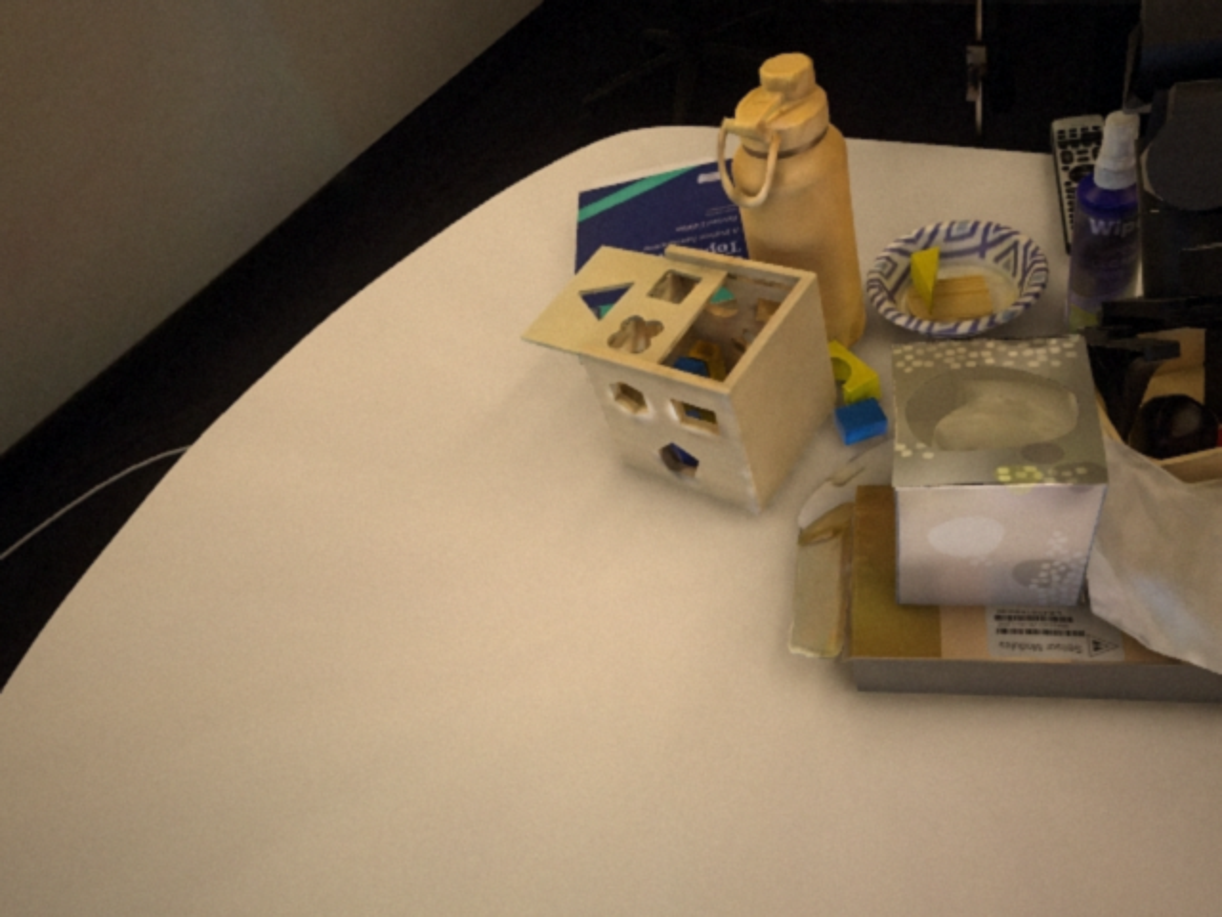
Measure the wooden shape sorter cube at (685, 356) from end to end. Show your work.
Actual size ~ 25.5 cm
Edge pixels: (546, 306), (830, 410)
Size in the image = sqrt((830 - 546)**2 + (410 - 306)**2) = 302 px
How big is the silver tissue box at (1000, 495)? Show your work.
Actual size ~ 16.7 cm
Edge pixels: (998, 338), (1002, 605)
Size in the image = sqrt((1002 - 998)**2 + (605 - 338)**2) = 267 px
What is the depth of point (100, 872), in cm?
73.1
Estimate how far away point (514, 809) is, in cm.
67.3
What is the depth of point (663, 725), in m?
0.683
